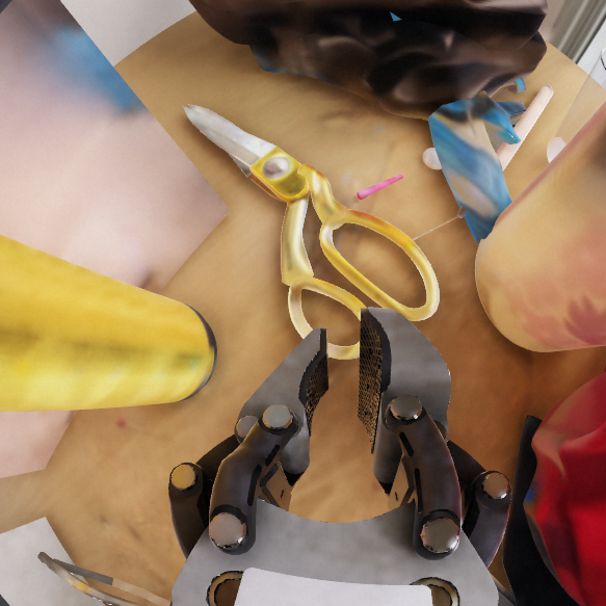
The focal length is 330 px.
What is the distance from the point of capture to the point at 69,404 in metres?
0.072

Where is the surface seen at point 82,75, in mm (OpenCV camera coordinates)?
(-75, -73, 72)

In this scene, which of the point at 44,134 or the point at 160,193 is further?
the point at 160,193

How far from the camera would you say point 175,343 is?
0.116 metres

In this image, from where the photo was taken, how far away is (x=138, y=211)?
12.8cm

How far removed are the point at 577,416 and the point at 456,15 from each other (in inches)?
7.64

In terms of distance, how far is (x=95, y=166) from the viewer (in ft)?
0.323

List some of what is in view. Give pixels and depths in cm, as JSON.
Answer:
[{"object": "yellow thread cone", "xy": [15, 361], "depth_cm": 4.9}, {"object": "gold handled scissors", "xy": [291, 181], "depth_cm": 15.7}, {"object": "blue striped strip", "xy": [470, 174], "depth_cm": 13.4}, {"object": "pale pink rod", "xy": [544, 95], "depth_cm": 15.1}]

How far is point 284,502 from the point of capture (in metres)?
0.085

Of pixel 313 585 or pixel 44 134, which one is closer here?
pixel 313 585

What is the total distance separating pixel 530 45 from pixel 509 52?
2.2 centimetres

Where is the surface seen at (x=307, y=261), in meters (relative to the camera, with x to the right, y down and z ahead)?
(0.002, -0.019, 0.150)

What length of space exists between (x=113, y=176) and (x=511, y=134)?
19.9 cm

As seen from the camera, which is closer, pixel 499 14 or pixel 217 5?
pixel 499 14

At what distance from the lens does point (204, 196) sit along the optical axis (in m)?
0.152

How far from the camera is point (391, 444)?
7.9cm

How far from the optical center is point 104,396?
8.4 centimetres

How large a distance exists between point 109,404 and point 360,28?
21.1 cm
